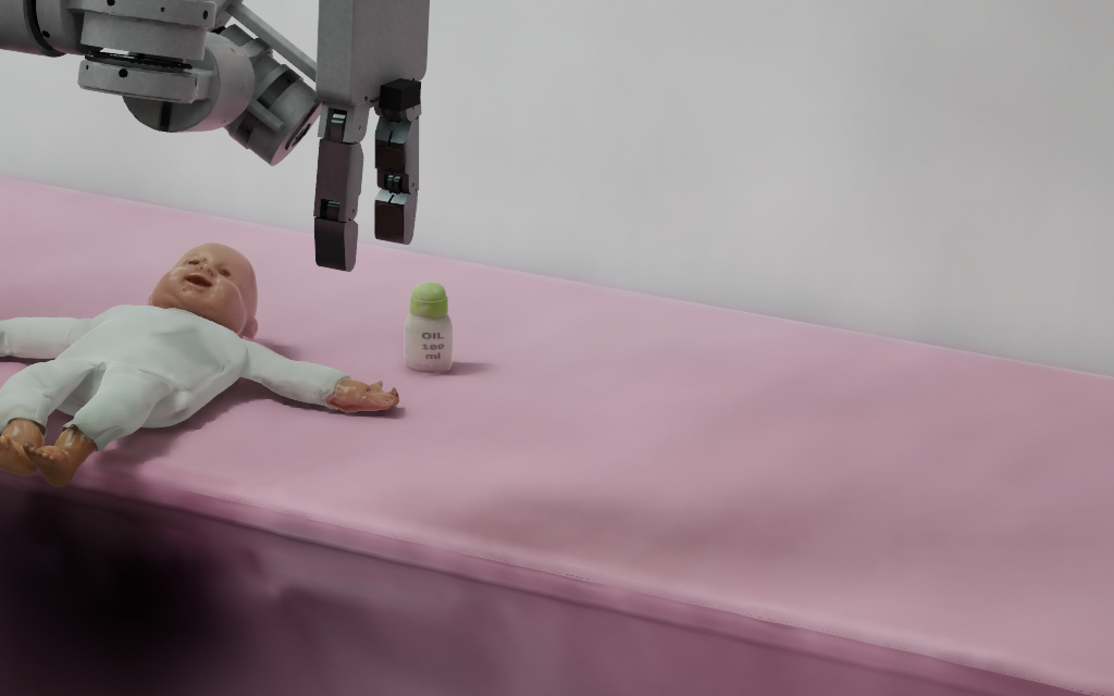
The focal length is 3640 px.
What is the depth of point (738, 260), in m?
4.270
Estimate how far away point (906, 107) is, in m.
4.117
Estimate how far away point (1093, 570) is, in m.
3.509
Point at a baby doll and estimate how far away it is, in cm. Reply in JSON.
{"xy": [164, 382], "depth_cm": 380.5}
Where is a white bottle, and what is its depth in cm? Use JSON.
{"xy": [429, 352], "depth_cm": 400.8}
